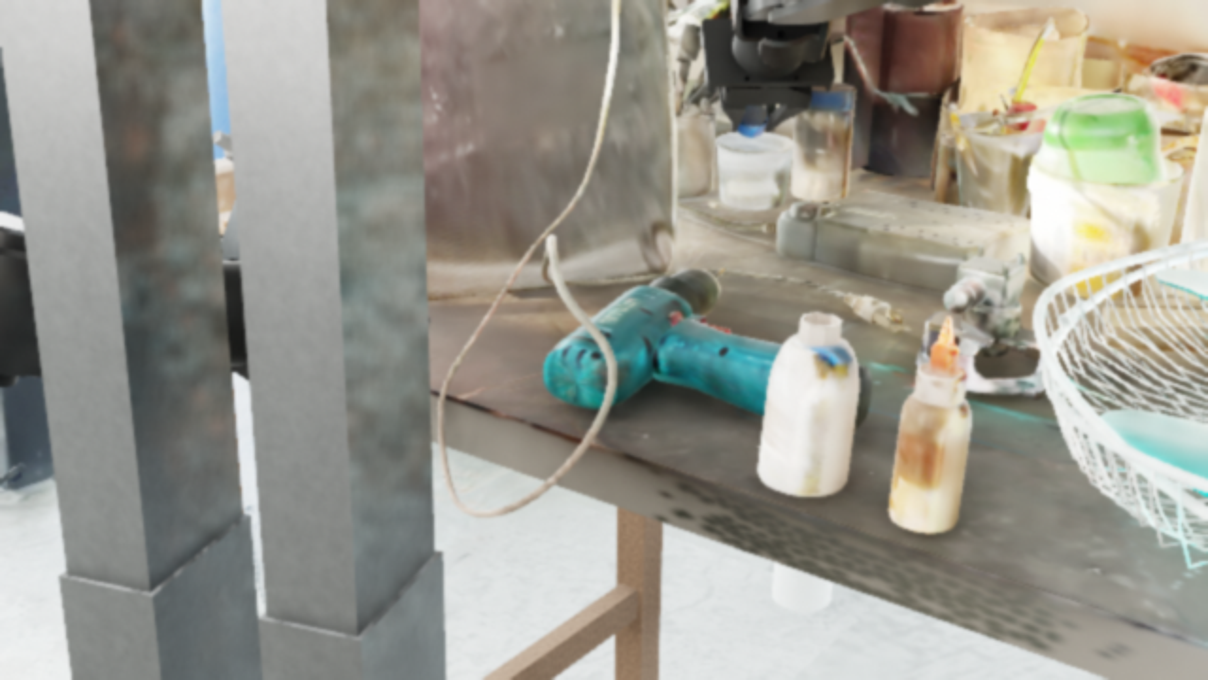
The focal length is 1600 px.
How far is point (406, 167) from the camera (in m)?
0.607
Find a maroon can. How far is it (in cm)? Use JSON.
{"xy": [929, 34], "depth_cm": 142.5}
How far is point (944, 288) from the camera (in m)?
1.170
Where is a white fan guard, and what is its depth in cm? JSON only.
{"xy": [1076, 276], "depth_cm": 90.5}
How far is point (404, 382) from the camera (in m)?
0.631
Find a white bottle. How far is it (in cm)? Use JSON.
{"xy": [805, 378], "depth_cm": 84.2}
